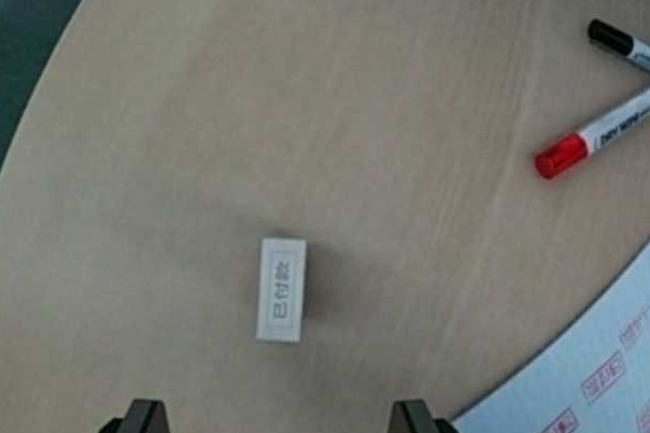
Width-wise, the small stamp comes in at 0.6 inches.
The maximum extent of the small stamp is roughly 1.3 inches.
The distance from the camera to the small stamp is 5.5 inches.
